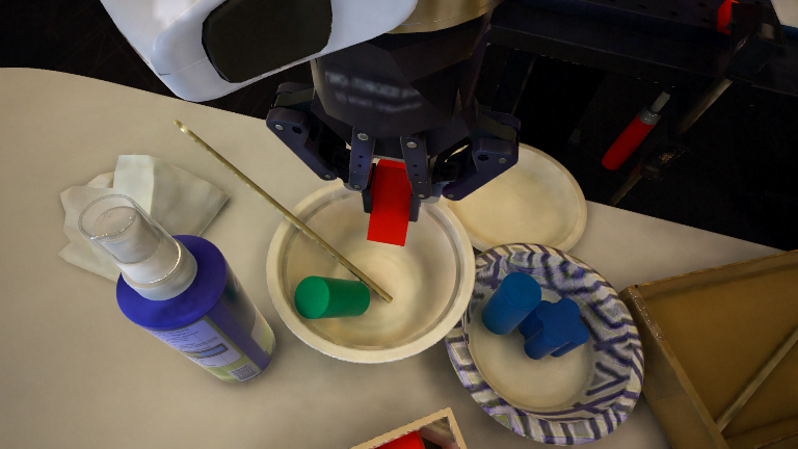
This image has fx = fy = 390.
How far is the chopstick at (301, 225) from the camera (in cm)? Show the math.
Physical span: about 21.0 cm
Edges: (174, 120), (391, 301)
Span in the image = sqrt((391 - 174)^2 + (301 - 120)^2) = 283 px
Depth = focal length * physical span / span in the image = 390 * 21.0 / 283 = 28.9 cm
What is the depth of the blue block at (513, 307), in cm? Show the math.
Physical span: about 2.8 cm
Edges: (496, 290), (524, 318)
Span in the image = sqrt((524 - 496)^2 + (318 - 290)^2) = 40 px
Depth = focal length * physical span / span in the image = 390 * 2.8 / 40 = 27.3 cm
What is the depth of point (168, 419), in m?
0.279
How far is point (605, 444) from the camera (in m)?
0.290
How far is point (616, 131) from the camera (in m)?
1.586
